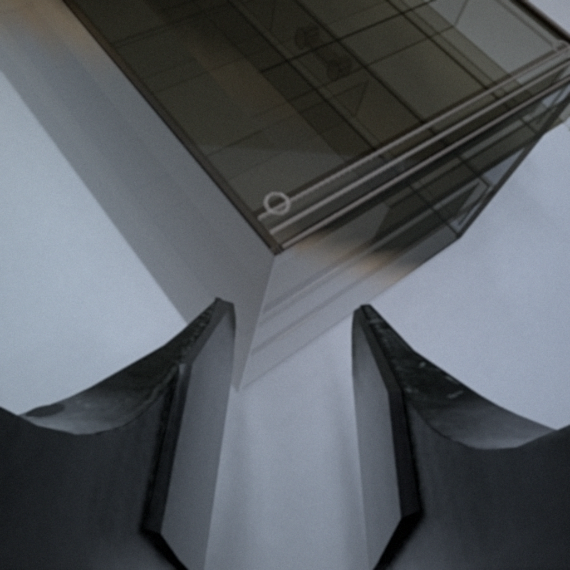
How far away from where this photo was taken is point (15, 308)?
0.213 meters

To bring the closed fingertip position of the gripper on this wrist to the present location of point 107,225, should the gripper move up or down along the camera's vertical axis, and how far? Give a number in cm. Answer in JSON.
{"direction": "up", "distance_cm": 3.0}

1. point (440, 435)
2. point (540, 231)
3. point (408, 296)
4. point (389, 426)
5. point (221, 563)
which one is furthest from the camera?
point (540, 231)

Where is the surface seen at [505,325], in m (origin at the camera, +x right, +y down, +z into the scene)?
(0.099, 0.018, 0.244)

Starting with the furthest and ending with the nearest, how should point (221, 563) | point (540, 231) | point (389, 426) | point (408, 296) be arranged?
point (540, 231)
point (408, 296)
point (221, 563)
point (389, 426)

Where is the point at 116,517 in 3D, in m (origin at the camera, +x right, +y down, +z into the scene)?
(-0.021, 0.029, 0.067)

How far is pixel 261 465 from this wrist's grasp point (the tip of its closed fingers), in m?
0.084

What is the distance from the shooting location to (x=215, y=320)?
12.5 cm

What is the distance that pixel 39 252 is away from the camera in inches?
8.88

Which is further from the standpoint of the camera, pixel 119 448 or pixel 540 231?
pixel 540 231

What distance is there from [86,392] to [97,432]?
1.12 inches

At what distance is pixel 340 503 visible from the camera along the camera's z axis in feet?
0.648

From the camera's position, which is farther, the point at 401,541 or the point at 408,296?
the point at 408,296

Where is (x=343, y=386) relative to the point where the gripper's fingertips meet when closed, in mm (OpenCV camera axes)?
(22, 37, 74)

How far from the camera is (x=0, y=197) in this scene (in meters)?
0.235

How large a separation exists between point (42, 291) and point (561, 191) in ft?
0.857

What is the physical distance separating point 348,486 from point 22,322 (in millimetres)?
140

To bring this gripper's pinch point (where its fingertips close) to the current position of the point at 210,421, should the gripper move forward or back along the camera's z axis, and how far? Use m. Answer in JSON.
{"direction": "back", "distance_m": 0.027}

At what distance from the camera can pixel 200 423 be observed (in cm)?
10.7

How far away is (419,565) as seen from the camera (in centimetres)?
8.2

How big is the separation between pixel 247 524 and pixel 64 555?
14.8 centimetres

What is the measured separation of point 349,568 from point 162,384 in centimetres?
13.4

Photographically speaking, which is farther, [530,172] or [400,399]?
[530,172]

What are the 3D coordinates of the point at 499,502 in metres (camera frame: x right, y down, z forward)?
(0.019, 0.020, 0.049)

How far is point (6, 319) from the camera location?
210mm

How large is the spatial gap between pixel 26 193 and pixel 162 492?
0.638 feet

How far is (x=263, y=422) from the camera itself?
0.207 metres
